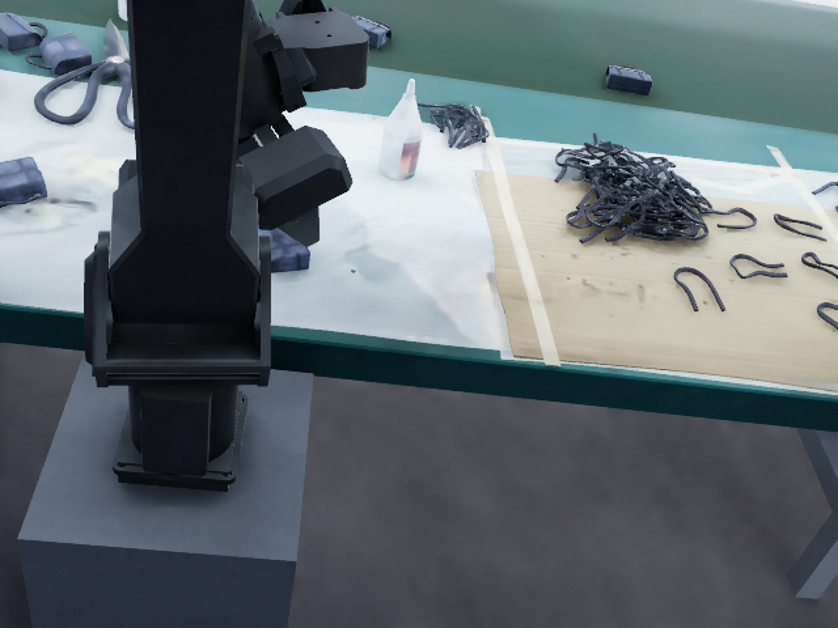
The width across the white glue bottle near (x=394, y=153) works out to 0.032 m.
A ruler laid along the white glue bottle near (x=394, y=153) would read about 0.070 m.
The white glue bottle near (x=394, y=153) and the purse near (x=64, y=51) are 0.305 m apart.
